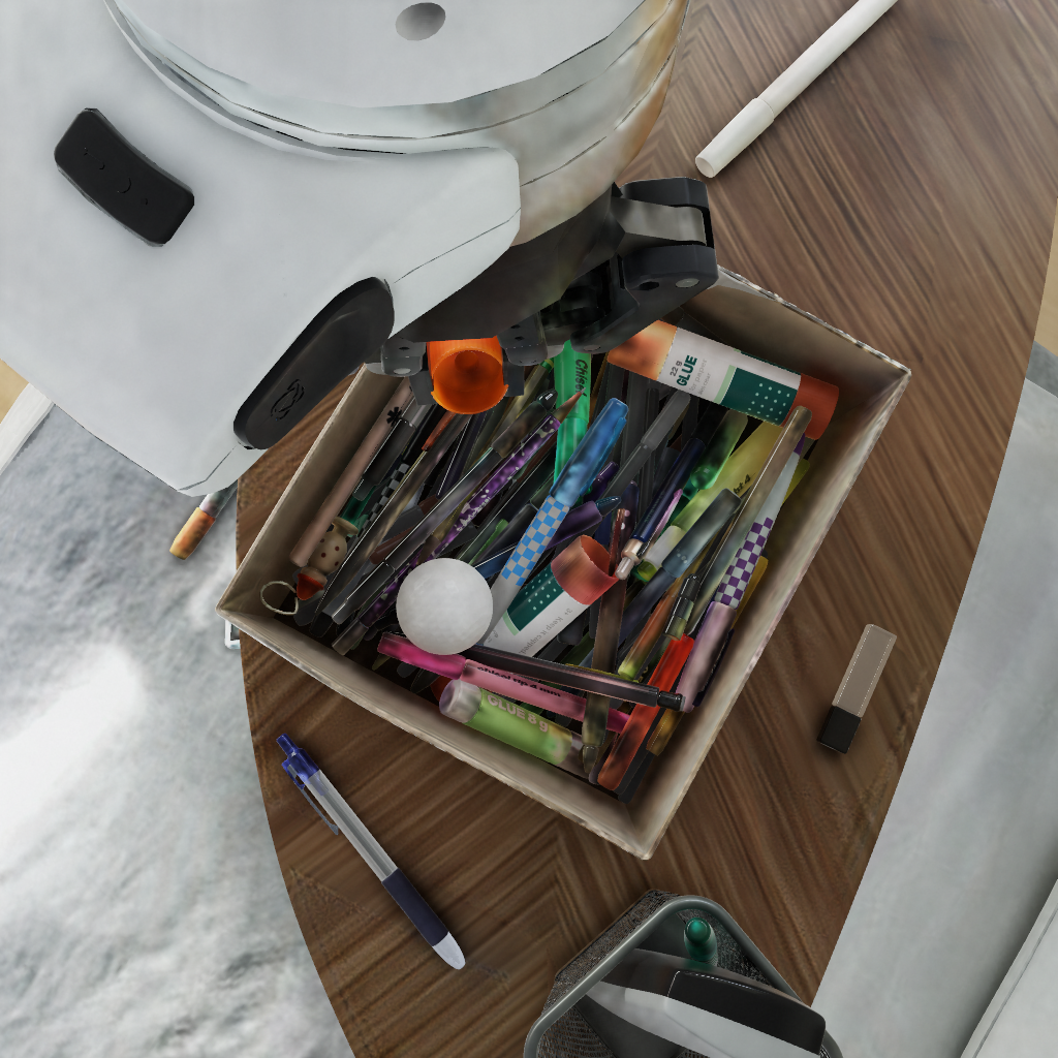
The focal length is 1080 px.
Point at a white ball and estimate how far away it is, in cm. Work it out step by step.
Position in the image: (435, 615)
Edges: (401, 628), (487, 584)
Size in pixels = √((487 − 401)² + (628 − 584)²) = 97 px
Physical size ≈ 4.2 cm
Distance = focal length × physical size / size in pixels = 1080 × 4.2 / 97 = 46.8 cm
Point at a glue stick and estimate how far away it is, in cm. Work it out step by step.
Position in the image: (756, 397)
Edges: (713, 402), (734, 348)
Size in pixels = √((734 − 713)² + (402 − 348)²) = 58 px
Physical size ≈ 2.6 cm
Distance = focal length × physical size / size in pixels = 1080 × 2.6 / 58 = 48.4 cm
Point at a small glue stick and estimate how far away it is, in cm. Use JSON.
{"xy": [494, 713], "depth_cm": 48.6}
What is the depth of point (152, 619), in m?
1.014
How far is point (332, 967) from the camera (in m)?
0.517
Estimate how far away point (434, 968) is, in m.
0.519
